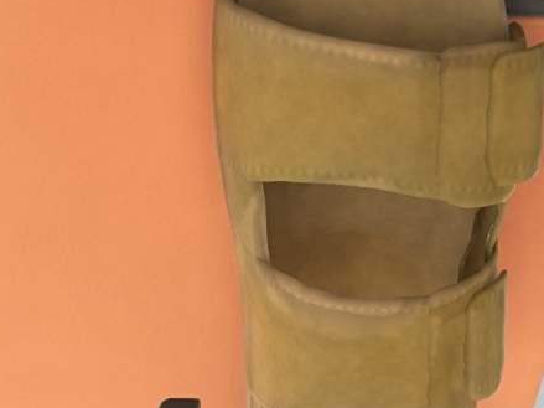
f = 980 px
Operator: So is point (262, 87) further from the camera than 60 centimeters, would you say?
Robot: no
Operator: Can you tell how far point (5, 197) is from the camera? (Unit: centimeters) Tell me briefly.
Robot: Somewhere near 33.7 centimeters.
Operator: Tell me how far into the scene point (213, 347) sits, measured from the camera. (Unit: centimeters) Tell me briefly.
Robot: About 37.7 centimeters.
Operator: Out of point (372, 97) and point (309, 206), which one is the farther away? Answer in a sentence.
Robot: Point (309, 206) is the farther one.
